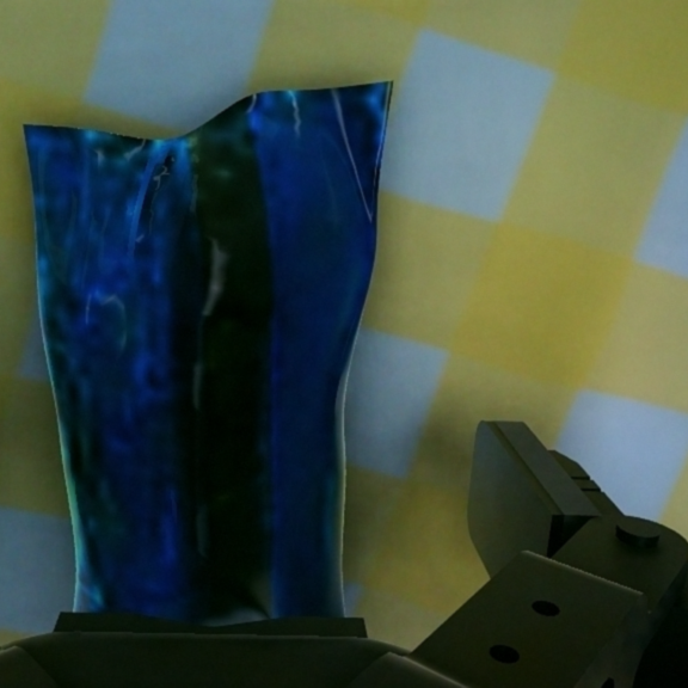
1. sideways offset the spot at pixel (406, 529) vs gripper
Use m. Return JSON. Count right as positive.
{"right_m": 0.036}
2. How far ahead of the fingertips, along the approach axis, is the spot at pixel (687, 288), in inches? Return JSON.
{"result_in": 0.7}
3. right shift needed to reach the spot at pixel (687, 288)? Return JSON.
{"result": true}
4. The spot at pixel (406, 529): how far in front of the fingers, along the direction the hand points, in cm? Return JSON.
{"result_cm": 1.8}
